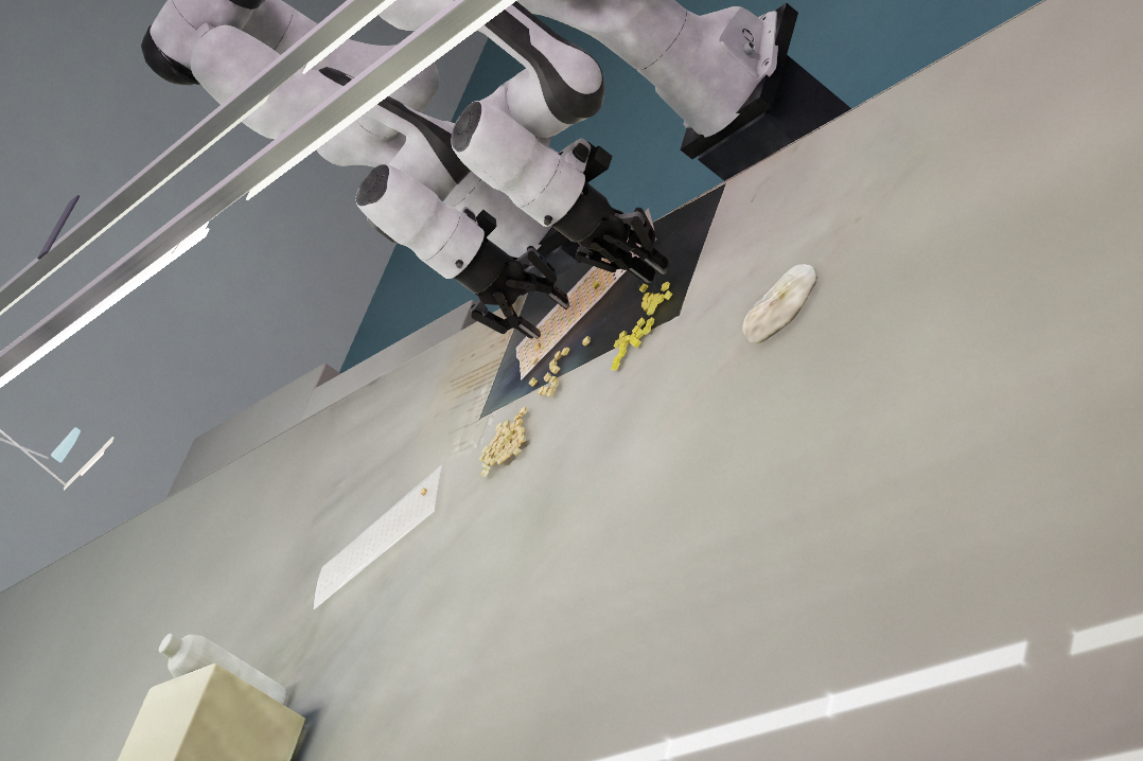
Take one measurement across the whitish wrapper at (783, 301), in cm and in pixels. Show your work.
Real size ≈ 11.8 cm
Endpoints: (747, 338), (816, 269)
Size in the image = √((816 − 747)² + (338 − 269)²) = 98 px
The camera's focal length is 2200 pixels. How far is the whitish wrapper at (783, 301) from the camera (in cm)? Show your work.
Distance from the camera = focal length × real size ÷ size in the image = 2200 × 11.8 ÷ 98 = 264.9 cm
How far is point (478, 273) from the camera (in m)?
3.129
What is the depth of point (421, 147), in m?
3.149
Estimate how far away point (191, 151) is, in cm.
267.2
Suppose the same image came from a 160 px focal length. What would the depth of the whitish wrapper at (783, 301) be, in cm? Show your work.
Distance from the camera = focal length × real size ÷ size in the image = 160 × 11.8 ÷ 98 = 19.3 cm
